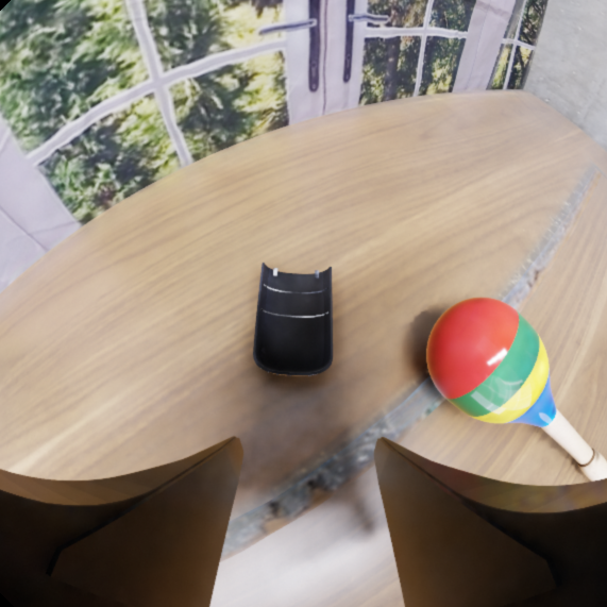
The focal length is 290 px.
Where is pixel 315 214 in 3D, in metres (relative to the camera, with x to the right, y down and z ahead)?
(0.008, -0.066, 0.209)

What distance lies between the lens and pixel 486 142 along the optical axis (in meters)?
0.278

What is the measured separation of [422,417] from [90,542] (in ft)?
0.506

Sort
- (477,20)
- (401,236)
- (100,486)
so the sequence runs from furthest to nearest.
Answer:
(477,20), (401,236), (100,486)

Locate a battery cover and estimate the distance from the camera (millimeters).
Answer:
(283,322), 167 millimeters

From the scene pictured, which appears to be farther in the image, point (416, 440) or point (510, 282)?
point (510, 282)

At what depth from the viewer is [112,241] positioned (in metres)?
0.202

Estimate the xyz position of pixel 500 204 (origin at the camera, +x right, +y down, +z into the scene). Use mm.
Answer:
(184, -93, 222)

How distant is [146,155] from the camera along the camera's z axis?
0.210 metres

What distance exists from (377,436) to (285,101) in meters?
0.300

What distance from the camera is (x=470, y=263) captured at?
7.47 inches

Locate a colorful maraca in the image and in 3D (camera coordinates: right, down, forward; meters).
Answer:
[508,382], at (0.086, 0.033, 0.099)

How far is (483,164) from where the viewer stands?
9.96 inches

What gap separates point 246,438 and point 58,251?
23.5 centimetres

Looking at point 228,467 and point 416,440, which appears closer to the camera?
point 228,467

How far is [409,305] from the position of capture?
0.571ft

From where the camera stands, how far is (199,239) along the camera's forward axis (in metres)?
0.200

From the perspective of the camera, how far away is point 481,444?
13.2cm

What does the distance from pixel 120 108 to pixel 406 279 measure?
0.250 meters
